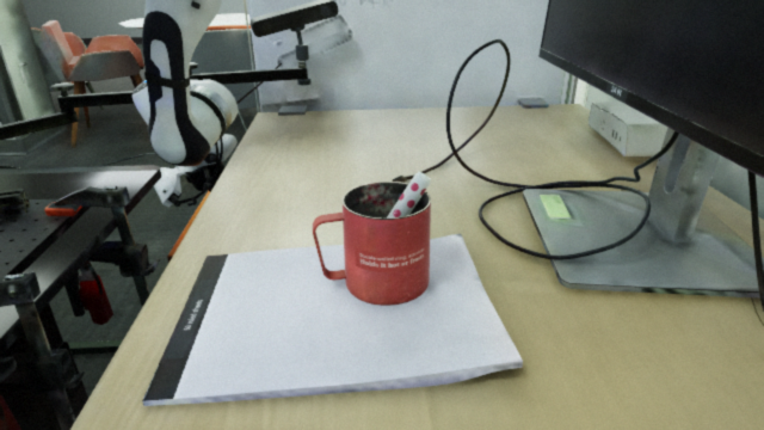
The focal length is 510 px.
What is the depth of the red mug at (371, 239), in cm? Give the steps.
Real span ~ 12.1 cm
Edge pixels: (371, 183), (371, 304)
Apparent span = 304 - 183 = 121 px
Distance from the camera = focal length * real span / apparent span = 510 * 12.1 / 121 = 51.0 cm
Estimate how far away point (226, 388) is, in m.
0.392
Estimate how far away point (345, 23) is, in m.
1.092
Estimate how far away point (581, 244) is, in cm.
58.1
